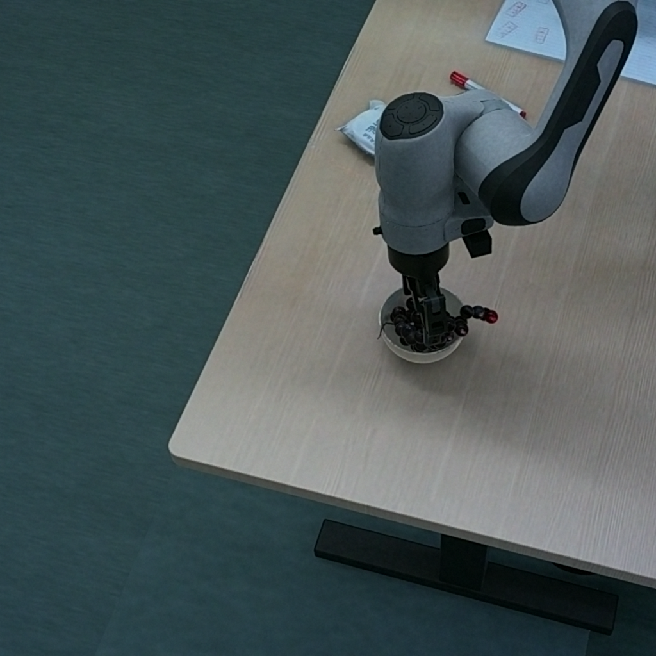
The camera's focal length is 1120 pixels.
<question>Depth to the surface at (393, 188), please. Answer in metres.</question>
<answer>From where the picture was taken, the surface at (393, 188) is about 1.23 metres away.</answer>
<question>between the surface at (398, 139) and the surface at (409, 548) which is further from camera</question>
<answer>Comparing how far the surface at (398, 139) and the surface at (409, 548) are from the camera, the farther is the surface at (409, 548).</answer>
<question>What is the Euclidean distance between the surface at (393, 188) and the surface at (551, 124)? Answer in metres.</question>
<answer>A straight line from the surface at (393, 188) to the surface at (551, 124) would be 0.18 metres long.</answer>
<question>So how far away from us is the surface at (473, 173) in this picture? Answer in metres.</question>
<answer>Along the camera's viewing axis, the surface at (473, 173) is 1.22 metres out.</answer>
